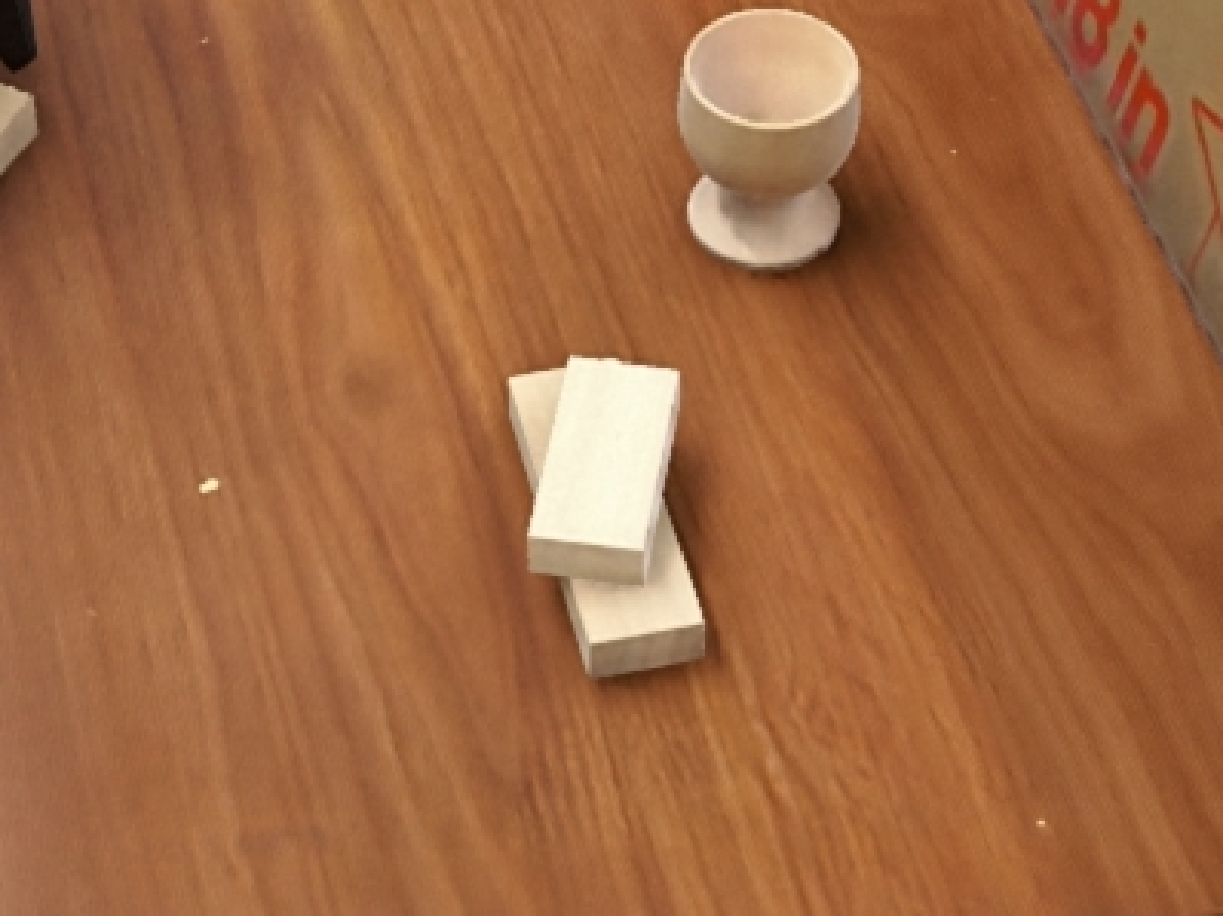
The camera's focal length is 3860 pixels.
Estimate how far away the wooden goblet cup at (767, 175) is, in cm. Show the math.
True size ≈ 7.1 cm
Endpoints: (767, 9), (767, 271)
Apparent size = 271 - 9 = 262 px
Distance from the camera = focal length · true size / apparent size = 3860 · 7.1 / 262 = 104.6 cm
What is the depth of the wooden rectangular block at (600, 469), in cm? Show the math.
True size ≈ 3.0 cm
Endpoints: (545, 459), (664, 482)
Apparent size = √((664 - 545)² + (482 - 459)²) = 121 px
Distance from the camera = focal length · true size / apparent size = 3860 · 3.0 / 121 = 95.7 cm
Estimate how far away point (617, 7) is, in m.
1.119
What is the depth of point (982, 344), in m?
1.022
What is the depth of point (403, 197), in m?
1.063
